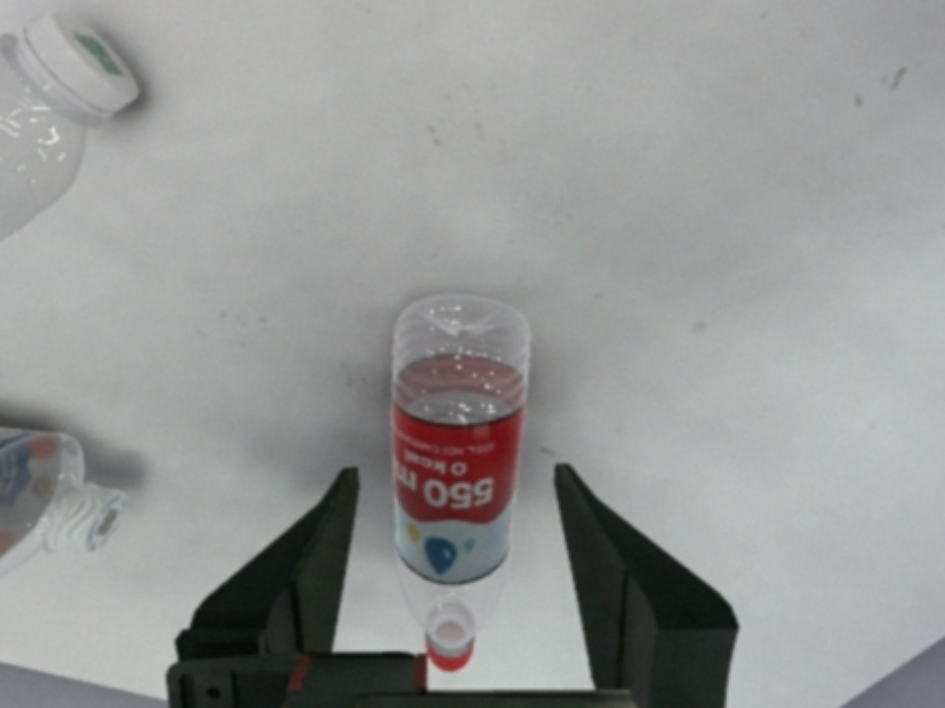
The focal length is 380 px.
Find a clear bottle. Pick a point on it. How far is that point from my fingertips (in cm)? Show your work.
Where the fingertips would meet: at (459, 496), depth ≈ 17.6 cm
Clear bottle: at (448, 551), depth ≈ 17.3 cm
Ahead = object depth - fingertip depth = 17.3 - 17.6 = -0.3 cm
Right of the fingertips ≈ -0.5 cm
Down from the fingertips ≈ 2.4 cm
Straight-line distance = √(ahead² + right² + down²) = √((-0.3)² + (-0.5)² + 2.4²) = 2.5 cm
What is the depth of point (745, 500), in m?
0.253
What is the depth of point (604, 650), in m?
0.127
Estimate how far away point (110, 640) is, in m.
0.288
